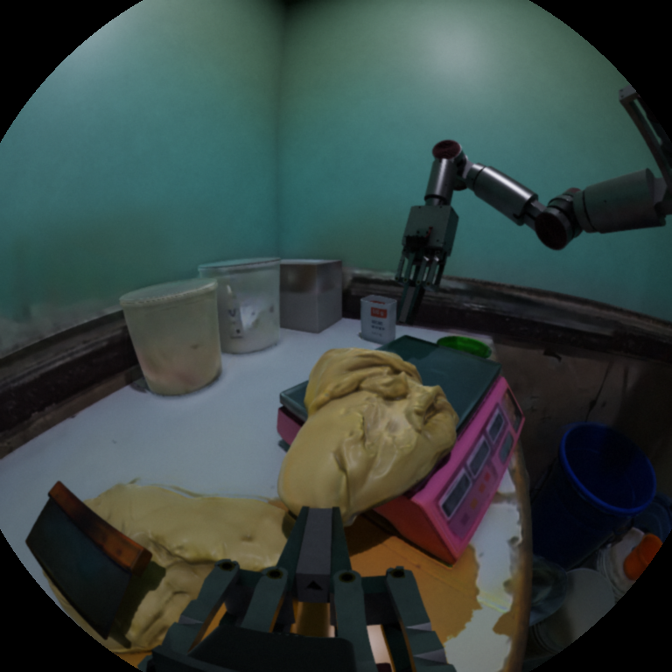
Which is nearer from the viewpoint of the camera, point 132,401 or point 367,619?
point 367,619

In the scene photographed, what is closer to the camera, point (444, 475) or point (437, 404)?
point (444, 475)

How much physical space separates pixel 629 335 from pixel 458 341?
80.5cm

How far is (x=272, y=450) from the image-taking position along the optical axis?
0.413 meters

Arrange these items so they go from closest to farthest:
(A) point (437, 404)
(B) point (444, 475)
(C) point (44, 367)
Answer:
(B) point (444, 475), (A) point (437, 404), (C) point (44, 367)

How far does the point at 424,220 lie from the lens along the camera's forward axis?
16.29 inches

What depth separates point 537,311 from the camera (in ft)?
2.513

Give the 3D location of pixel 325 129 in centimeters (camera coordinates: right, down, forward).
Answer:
(-4.6, -85.9, 88.3)

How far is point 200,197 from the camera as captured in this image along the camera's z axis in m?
0.720

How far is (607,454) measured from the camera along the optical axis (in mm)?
650

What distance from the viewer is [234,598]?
60 millimetres

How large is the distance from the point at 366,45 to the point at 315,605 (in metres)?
1.600

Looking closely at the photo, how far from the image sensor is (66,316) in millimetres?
405

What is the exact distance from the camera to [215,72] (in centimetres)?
55.6

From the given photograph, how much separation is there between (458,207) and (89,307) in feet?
3.792

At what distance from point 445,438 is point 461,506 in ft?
0.302

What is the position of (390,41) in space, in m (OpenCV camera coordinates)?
(0.228, -1.226, 0.602)

